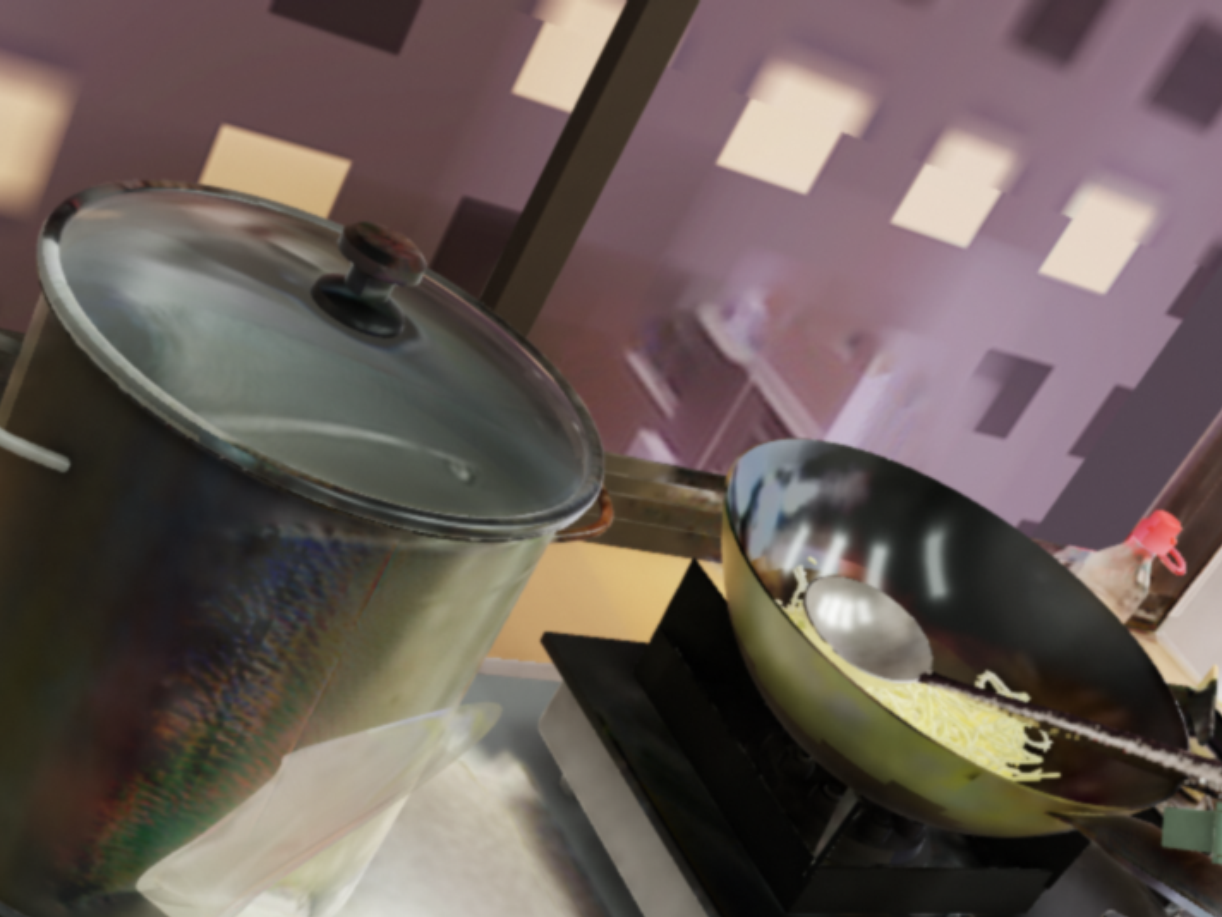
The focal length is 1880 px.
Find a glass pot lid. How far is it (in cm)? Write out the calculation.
Location: (443, 390)
Opposite edges: (43, 222), (602, 480)
Size in the image = √((602 − 43)² + (480 − 222)²) = 616 px
Physical size ≈ 31.2 cm
Depth = focal length × physical size / size in the image = 1880 × 31.2 / 616 = 95.2 cm
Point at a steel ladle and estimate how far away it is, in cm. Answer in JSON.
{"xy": [855, 636], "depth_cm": 135.4}
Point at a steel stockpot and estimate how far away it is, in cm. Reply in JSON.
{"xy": [57, 651], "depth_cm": 94.2}
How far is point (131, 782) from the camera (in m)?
0.97
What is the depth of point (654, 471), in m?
1.87
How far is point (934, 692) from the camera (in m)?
1.38
